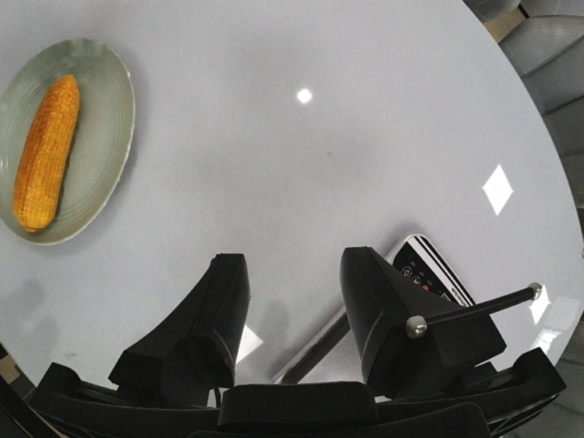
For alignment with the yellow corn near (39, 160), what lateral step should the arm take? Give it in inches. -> Left: 7.7 inches.
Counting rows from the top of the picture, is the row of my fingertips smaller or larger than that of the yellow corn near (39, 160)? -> Larger.
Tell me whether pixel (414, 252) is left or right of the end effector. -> Right.
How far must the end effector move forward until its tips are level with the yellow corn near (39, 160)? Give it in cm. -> 5.1 centimetres.
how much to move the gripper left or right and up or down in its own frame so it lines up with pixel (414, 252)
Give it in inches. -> Right: 4.2 inches, then down: 1.8 inches.
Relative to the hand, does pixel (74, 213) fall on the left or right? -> Left.
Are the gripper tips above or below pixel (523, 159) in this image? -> Below.
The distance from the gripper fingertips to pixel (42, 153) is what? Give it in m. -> 0.210 metres.
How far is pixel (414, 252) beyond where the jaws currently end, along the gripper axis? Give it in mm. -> 83 millimetres.
